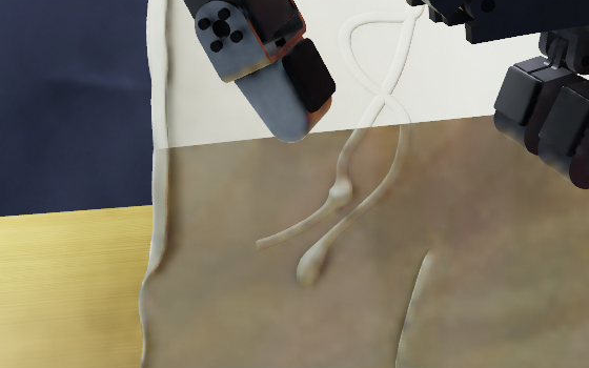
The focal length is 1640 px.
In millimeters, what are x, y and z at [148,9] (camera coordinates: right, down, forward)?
(-94, -112, 1056)

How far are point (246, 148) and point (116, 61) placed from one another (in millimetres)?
944

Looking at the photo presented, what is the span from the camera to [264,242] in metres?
1.06

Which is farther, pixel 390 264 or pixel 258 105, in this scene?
pixel 390 264

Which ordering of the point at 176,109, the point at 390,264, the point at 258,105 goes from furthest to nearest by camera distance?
the point at 390,264 → the point at 176,109 → the point at 258,105

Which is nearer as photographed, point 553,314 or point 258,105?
point 258,105

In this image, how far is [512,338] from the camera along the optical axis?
1155 millimetres

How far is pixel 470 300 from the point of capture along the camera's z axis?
1128 mm

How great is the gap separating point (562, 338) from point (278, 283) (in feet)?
0.73

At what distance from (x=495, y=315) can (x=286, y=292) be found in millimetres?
157

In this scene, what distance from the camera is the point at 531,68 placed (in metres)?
0.55

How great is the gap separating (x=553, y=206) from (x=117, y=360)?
491 millimetres

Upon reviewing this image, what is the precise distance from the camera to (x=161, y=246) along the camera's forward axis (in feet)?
3.40

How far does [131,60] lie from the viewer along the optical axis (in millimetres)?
1940

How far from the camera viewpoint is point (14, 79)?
1.93 metres

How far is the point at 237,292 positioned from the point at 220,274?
0.02 m

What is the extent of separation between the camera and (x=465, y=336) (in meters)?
1.14

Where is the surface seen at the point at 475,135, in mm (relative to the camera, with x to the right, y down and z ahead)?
(117, -31, 1060)

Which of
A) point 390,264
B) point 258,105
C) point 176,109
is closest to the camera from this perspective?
point 258,105

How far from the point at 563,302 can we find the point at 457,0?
753 millimetres

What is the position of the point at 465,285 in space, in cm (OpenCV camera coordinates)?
(11.7, 6.9, 112.0)

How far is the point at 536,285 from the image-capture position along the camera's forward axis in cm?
113.6

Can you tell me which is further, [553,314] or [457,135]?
[553,314]
